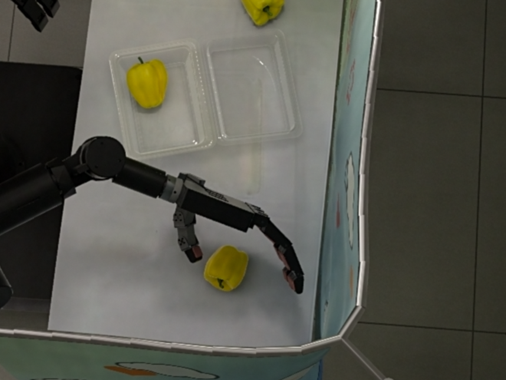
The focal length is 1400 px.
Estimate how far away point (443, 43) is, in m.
3.54
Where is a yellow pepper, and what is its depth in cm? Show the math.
Position in the image: (149, 84)
Opposite edges: (143, 106), (149, 61)
Span in the image = sqrt((149 - 143)^2 + (106 - 61)^2) = 45 px
Physical span ≈ 8.7 cm
Distance = focal length * physical span / span in the image = 1400 * 8.7 / 45 = 270.7 cm
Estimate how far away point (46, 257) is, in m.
3.02
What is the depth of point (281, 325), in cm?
263.9
